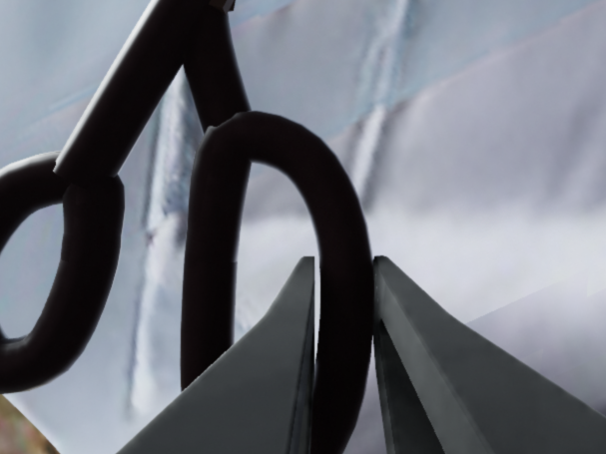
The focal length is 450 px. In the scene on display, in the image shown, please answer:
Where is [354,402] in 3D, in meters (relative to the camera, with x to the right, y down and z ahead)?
(0.011, 0.038, 0.099)

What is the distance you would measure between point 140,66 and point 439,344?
0.083 meters

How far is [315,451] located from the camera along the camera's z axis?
0.098 m

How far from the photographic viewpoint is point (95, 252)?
10.0 centimetres

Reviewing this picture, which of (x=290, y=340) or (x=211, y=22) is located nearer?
(x=290, y=340)

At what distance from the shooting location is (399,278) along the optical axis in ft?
0.289

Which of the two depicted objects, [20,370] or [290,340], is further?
[20,370]

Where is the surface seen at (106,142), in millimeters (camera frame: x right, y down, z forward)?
(-43, -19, 99)

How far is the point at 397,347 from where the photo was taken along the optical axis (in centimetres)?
7.9

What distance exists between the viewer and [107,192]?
0.332ft

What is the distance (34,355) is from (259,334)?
63 mm

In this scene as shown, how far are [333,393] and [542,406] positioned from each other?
0.181 ft

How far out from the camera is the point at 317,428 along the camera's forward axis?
9.9 centimetres

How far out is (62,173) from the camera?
0.098 meters

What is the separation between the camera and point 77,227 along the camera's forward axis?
0.100 m

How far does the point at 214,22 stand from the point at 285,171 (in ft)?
0.124
